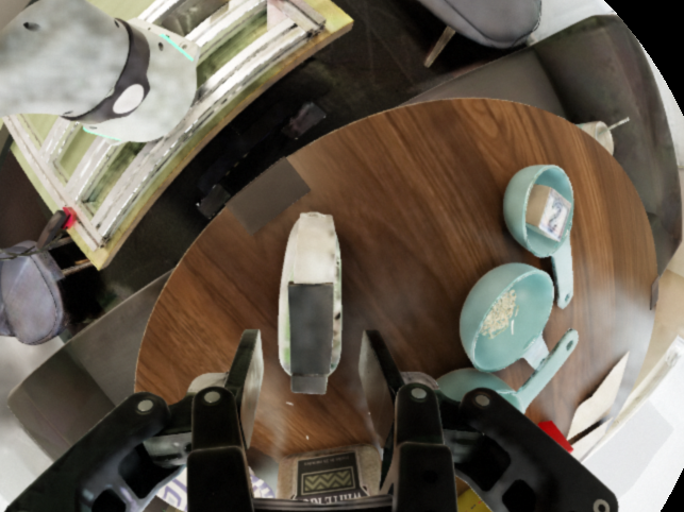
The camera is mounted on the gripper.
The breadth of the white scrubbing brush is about four centimetres.
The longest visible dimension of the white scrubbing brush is nine centimetres.
